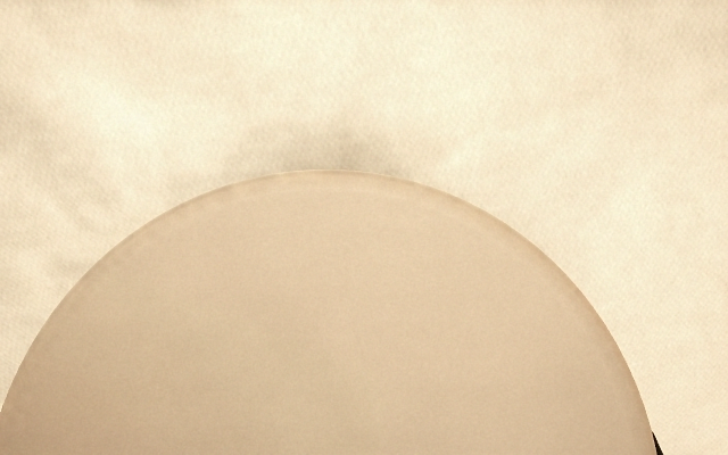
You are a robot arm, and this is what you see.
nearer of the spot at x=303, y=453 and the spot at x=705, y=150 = the spot at x=303, y=453
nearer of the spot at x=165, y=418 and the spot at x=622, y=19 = the spot at x=165, y=418
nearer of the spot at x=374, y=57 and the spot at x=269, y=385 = the spot at x=269, y=385
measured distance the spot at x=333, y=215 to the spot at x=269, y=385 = 2.3 cm
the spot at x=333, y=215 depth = 10.4 cm
